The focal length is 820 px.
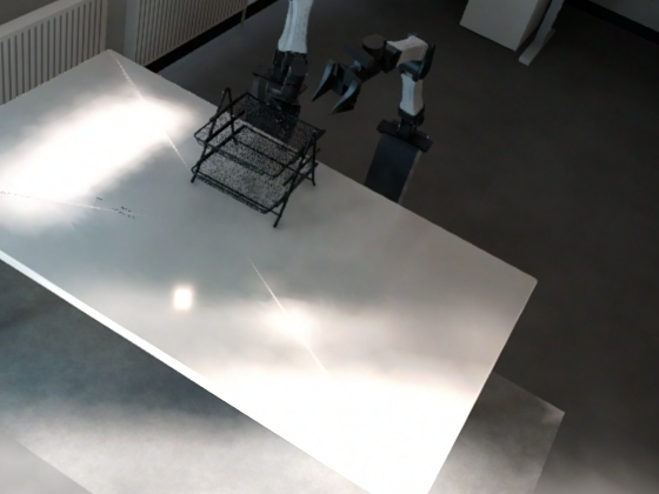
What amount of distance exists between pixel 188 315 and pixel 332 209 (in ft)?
2.091

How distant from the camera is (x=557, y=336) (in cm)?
343.3

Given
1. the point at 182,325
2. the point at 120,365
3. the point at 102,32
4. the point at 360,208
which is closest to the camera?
the point at 182,325

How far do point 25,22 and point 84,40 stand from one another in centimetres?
36.2

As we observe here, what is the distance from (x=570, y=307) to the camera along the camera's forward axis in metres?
3.586

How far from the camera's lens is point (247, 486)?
259.6cm

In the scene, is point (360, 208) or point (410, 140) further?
point (410, 140)

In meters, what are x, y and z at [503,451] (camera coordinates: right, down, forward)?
(0.623, 0.733, 2.939)

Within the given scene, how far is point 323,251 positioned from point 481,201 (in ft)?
5.937

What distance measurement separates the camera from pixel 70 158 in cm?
239.1

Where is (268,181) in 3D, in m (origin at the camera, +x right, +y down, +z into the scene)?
(-0.182, -0.197, 2.460)

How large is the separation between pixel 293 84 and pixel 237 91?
5.296ft

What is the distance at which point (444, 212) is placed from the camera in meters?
3.859

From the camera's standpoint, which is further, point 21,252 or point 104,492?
point 104,492

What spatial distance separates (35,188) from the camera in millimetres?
2267

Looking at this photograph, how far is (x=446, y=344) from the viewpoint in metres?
2.219

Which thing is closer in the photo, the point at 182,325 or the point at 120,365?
the point at 182,325

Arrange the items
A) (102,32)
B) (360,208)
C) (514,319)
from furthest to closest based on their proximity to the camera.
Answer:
(102,32)
(360,208)
(514,319)

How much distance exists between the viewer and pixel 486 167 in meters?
4.212

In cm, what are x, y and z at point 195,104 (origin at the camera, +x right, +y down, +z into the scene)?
(-44.7, -47.8, 273.2)

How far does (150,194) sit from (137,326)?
1.626ft

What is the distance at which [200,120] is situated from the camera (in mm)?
2673

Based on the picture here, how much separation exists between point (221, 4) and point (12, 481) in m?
2.666
